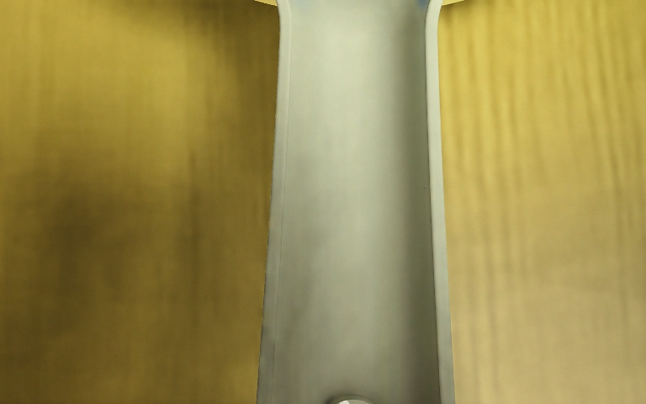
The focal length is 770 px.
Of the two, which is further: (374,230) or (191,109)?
(191,109)

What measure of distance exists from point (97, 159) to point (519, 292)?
0.110m

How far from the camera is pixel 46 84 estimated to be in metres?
0.196

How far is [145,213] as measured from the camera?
0.627 feet

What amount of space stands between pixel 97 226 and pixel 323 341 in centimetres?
8.9

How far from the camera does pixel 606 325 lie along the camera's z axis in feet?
0.613

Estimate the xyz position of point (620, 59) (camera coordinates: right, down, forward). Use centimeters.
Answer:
(7.6, -3.7, 19.6)

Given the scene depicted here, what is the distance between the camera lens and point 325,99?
0.138 metres

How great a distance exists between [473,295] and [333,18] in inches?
3.16

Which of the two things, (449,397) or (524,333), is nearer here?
(449,397)

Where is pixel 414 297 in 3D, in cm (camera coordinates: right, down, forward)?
(1.4, 1.5, 12.2)

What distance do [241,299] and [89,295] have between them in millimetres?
37

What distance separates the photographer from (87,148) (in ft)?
0.635

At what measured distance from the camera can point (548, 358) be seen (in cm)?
18.6

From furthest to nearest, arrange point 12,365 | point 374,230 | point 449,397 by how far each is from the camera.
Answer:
point 12,365, point 374,230, point 449,397

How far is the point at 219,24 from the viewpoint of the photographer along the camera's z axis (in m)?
0.198

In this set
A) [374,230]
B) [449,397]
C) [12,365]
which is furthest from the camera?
[12,365]

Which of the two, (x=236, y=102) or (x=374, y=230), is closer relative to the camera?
(x=374, y=230)

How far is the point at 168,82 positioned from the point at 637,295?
0.128 metres

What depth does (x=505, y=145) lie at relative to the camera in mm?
193

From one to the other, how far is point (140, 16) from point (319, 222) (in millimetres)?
98

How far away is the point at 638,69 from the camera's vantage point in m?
0.196

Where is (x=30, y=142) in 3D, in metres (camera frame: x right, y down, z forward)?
(-0.074, -0.015, 0.194)
